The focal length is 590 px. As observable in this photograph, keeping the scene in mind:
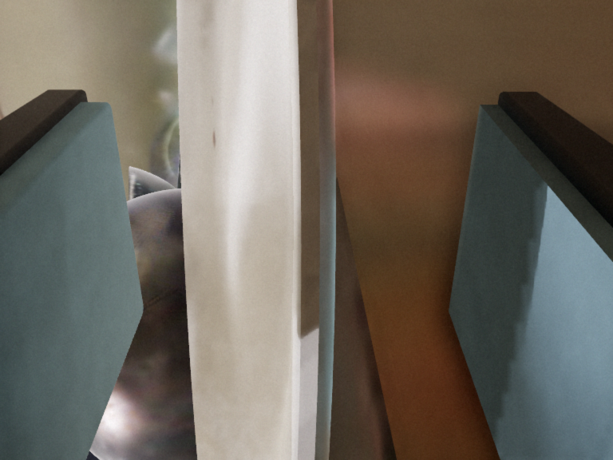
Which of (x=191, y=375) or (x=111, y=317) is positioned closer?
(x=111, y=317)

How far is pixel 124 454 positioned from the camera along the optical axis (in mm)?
327

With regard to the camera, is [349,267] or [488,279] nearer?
[488,279]

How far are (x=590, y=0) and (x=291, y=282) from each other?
94mm

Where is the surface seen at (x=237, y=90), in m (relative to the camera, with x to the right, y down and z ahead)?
(-0.018, -0.037, 0.158)

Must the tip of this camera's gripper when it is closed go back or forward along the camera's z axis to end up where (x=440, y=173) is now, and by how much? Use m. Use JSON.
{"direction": "forward", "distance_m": 0.027}

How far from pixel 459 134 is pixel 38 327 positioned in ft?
0.258

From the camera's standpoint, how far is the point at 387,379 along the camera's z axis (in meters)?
0.080

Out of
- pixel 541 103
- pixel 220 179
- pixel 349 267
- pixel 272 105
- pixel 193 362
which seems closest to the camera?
pixel 541 103

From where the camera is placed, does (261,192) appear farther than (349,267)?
Yes

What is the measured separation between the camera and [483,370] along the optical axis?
6.3 cm

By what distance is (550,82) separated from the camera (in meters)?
0.116

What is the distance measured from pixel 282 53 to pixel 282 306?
4.5 centimetres

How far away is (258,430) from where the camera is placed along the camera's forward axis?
0.138m

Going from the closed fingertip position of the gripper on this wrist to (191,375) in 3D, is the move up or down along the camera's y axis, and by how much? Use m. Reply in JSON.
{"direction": "down", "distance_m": 0.058}

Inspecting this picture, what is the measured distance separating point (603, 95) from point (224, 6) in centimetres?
11.0

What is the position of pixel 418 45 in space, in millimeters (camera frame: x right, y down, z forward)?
(21, -35, 113)

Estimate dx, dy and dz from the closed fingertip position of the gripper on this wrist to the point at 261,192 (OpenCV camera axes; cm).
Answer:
(-0.8, -0.6, 5.6)

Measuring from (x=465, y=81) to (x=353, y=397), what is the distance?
0.062 metres

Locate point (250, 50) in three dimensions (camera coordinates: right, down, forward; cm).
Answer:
(-1.3, -4.1, 13.5)

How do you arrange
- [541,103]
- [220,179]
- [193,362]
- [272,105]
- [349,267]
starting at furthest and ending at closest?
[193,362], [220,179], [272,105], [349,267], [541,103]

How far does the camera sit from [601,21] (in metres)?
0.128

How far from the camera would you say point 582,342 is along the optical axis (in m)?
0.041

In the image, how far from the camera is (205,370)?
212 millimetres

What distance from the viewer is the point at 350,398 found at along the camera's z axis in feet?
0.295

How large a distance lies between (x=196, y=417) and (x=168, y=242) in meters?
0.133

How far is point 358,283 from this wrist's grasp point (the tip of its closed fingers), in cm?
2.0
